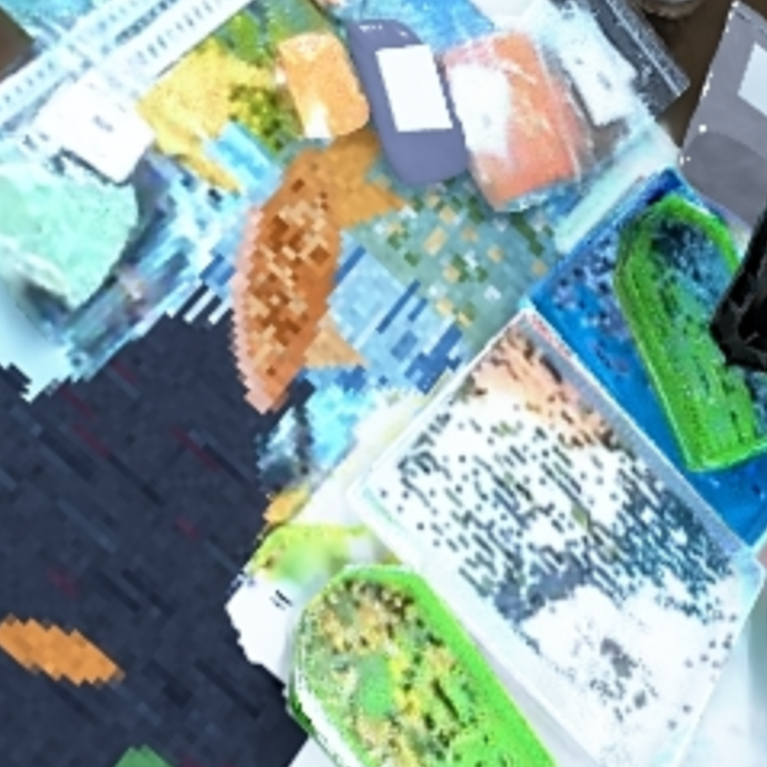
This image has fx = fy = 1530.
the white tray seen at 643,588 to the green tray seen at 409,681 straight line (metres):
0.082
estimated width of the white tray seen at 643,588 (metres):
0.117
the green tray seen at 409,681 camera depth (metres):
0.405
